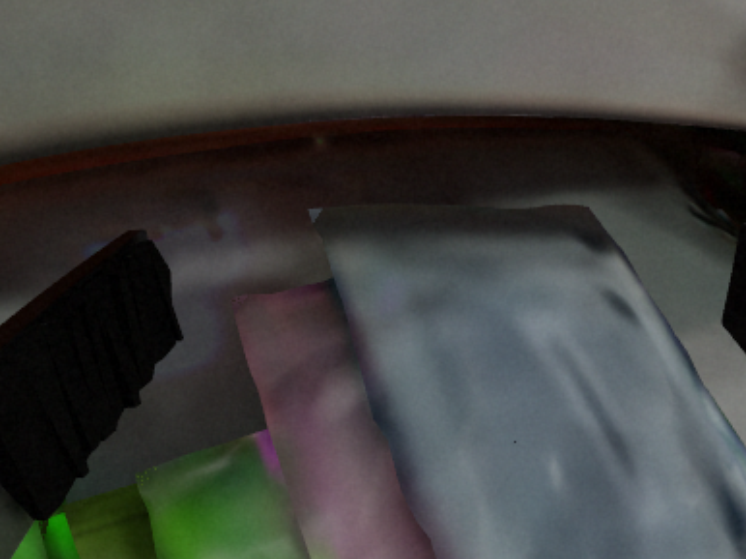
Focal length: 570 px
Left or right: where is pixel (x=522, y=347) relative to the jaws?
right
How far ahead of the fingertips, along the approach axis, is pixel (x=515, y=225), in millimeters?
55
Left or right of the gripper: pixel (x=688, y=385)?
right
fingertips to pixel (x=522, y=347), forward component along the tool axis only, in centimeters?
0.8
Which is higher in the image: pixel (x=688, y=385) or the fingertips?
the fingertips
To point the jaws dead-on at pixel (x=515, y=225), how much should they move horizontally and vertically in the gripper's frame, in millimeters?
right by 17 and down by 10
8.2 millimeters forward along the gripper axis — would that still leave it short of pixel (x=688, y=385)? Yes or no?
yes
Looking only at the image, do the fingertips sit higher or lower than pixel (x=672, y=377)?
higher
